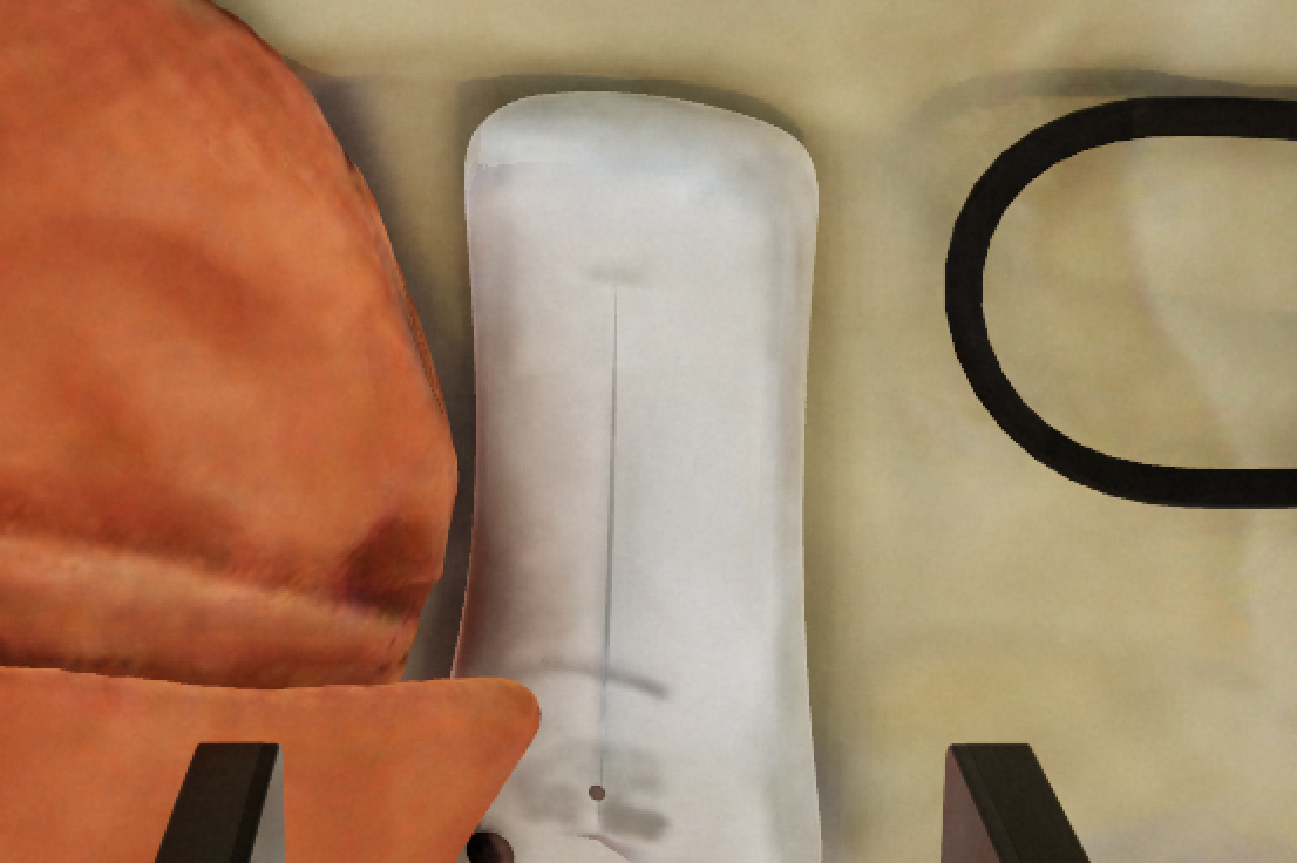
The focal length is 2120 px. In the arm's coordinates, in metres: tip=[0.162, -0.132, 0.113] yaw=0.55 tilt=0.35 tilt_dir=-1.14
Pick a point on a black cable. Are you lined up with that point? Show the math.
Black cable: pixel (1272, 123)
Spot straight below the gripper: (615, 201)
Gap right in the picture ≈ 0.083 m
Gap up in the picture ≈ 0.009 m
Picture right, in the arm's axes = (cos(yaw), sin(yaw)) = (cos(0.55), sin(0.55)) = (0.853, 0.523)
Picture up, in the arm's axes = (-sin(yaw), cos(yaw)) = (-0.523, 0.853)
Move = gap right × picture right + gap up × picture up = 0.083 × (0.853, 0.523) + 0.009 × (-0.523, 0.853) = (0.066, 0.051) m
Target = tip + move = (0.162, -0.132) + (0.066, 0.051) = (0.228, -0.081) m
Length of the move = √(0.066² + 0.051²) = 0.083 m
Lined up (within 0.02 m)? 0.083 ≥ 0.02, so no
